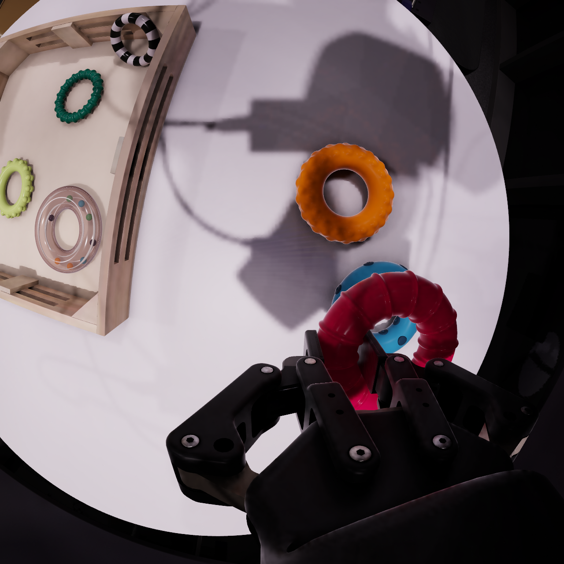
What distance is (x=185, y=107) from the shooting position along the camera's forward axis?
22.2 centimetres

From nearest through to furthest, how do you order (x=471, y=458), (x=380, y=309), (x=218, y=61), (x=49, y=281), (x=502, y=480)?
1. (x=502, y=480)
2. (x=471, y=458)
3. (x=380, y=309)
4. (x=218, y=61)
5. (x=49, y=281)

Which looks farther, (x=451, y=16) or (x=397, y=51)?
(x=451, y=16)

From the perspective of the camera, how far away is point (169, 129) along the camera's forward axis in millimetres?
226

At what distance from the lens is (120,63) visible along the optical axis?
0.658 feet

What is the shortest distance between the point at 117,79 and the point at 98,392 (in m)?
0.344

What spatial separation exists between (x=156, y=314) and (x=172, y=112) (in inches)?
7.66

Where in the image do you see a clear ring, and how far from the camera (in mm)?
(61, 194), 203 mm

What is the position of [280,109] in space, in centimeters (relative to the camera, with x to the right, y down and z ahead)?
(-0.1, -15.7, 23.0)

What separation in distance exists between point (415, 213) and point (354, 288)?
0.160 metres

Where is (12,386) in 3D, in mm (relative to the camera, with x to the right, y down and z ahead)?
(-387, 150, 264)

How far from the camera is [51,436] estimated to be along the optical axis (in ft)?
0.928

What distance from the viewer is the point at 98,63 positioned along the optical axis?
0.197m

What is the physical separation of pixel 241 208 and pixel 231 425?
0.653ft

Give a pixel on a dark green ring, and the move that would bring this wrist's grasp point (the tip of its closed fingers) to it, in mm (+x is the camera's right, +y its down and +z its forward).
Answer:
[63, 117], offset (-254, -203, 32)

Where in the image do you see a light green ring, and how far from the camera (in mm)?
[12,167], 199 mm

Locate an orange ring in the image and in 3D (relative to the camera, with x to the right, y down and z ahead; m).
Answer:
[316, 201], at (0.028, -0.065, 0.226)

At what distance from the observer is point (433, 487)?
55mm

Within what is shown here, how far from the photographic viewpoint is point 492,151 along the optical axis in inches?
9.76

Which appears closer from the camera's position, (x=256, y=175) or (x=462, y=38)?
(x=256, y=175)

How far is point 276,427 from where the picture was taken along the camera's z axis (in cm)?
29.3
